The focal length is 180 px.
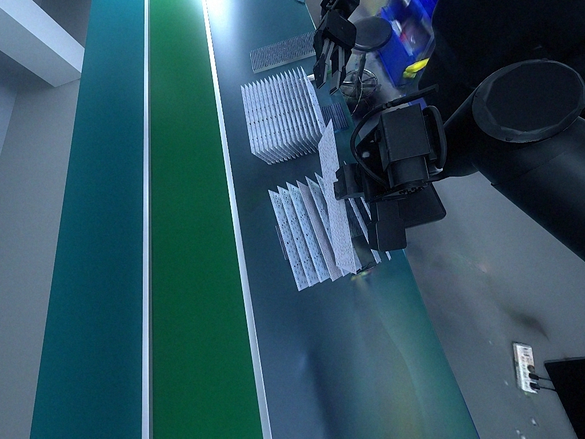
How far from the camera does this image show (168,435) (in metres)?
0.651

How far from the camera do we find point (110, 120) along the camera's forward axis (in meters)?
1.099

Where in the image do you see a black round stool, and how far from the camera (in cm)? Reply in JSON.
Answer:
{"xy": [373, 36], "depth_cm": 126.9}

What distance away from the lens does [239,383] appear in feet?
2.162

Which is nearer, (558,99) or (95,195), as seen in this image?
(558,99)

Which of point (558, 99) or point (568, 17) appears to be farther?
point (568, 17)

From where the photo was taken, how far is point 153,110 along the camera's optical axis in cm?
108.2

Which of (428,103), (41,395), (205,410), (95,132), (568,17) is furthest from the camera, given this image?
(95,132)

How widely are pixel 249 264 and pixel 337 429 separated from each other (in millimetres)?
609

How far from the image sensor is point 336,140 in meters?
0.835

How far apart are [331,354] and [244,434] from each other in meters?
0.404

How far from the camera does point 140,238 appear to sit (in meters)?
0.860

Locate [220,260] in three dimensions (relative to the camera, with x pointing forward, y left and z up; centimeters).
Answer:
(78.6, 31.4, -17.9)

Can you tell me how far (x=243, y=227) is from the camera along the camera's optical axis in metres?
0.796

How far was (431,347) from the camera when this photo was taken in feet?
1.945

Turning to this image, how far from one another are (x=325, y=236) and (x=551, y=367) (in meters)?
1.655

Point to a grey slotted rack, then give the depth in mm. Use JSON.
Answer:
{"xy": [280, 55], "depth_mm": 1002}

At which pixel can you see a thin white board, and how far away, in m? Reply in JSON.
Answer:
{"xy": [342, 227], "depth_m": 0.446}

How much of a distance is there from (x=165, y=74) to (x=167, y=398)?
1701 mm

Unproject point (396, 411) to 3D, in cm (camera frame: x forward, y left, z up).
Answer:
(56.6, -32.8, -60.5)
